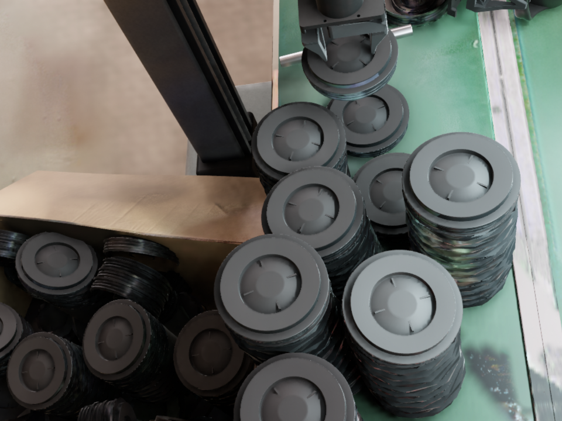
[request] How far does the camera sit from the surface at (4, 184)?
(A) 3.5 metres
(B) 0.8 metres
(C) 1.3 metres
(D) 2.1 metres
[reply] (D) 2.1 metres
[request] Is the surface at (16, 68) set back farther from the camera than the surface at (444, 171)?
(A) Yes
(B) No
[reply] (A) Yes
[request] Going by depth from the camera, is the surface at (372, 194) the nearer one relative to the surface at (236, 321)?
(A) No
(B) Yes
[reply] (A) No
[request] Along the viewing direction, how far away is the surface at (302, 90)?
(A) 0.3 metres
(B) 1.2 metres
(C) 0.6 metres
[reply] (B) 1.2 metres
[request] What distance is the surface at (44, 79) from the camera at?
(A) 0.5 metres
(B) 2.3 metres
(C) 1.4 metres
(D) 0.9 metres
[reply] (B) 2.3 metres
